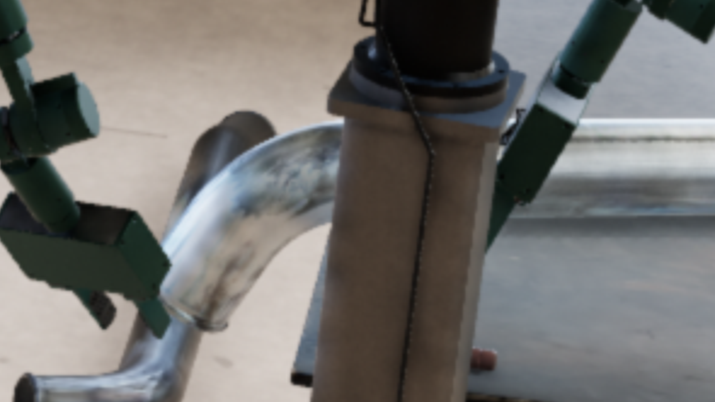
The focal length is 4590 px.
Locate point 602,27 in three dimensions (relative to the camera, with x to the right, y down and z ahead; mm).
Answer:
(217, -154, 4070)

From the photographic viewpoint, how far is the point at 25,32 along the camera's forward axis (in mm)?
4221

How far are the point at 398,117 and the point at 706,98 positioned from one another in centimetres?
119.4

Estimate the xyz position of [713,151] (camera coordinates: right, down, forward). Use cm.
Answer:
(35.8, -5.0, 460.1)

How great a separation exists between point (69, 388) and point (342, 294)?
89.07 inches

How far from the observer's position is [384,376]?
3.947 metres

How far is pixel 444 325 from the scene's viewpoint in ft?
12.861

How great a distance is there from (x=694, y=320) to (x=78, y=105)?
2.094 feet

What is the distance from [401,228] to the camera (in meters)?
3.897

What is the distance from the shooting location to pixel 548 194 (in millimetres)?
4550

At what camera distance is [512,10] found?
5.189 m

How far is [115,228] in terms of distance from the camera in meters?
4.333

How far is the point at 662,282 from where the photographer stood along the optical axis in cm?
448.6

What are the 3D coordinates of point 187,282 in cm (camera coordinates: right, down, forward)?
(-16.6, 7.9, 449.3)

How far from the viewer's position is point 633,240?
4.579m
